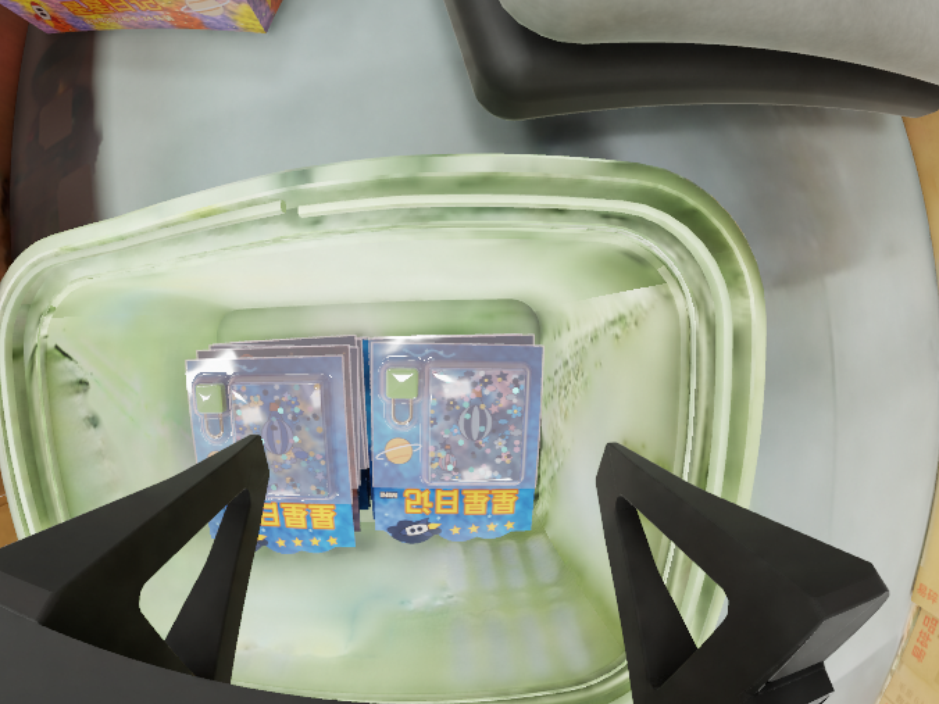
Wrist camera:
### What's the distance to the blue packet @ 461,465 from the camera position? Measure in mm.
256mm

### What width must the gripper clear to close on the blue packet @ 461,465? Measure in mm.
97mm

